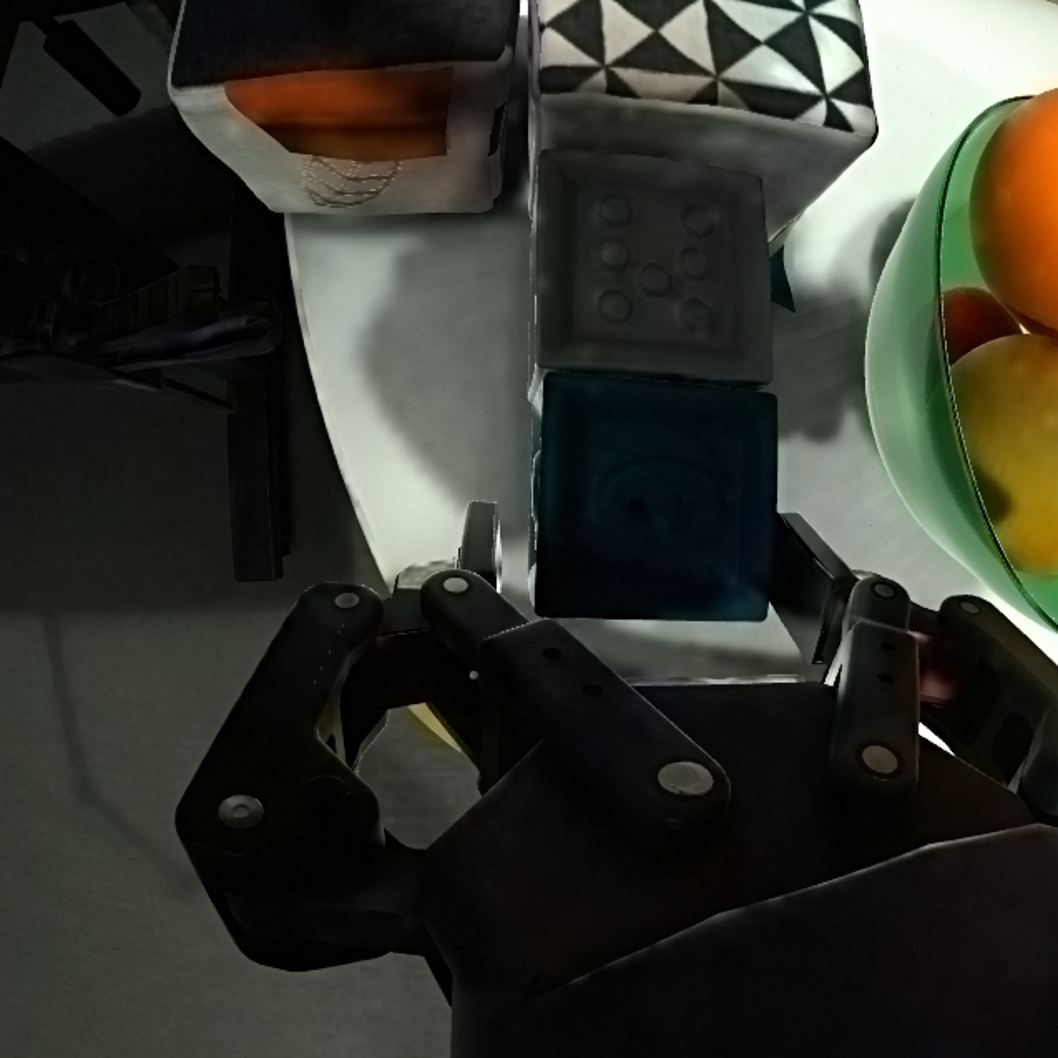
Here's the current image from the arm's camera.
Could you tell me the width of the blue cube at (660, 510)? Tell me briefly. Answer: roughly 2.3 in
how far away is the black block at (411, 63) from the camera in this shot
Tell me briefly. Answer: Depth: 4.4 in.
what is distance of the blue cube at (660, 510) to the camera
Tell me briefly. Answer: Looks like 5.8 in.
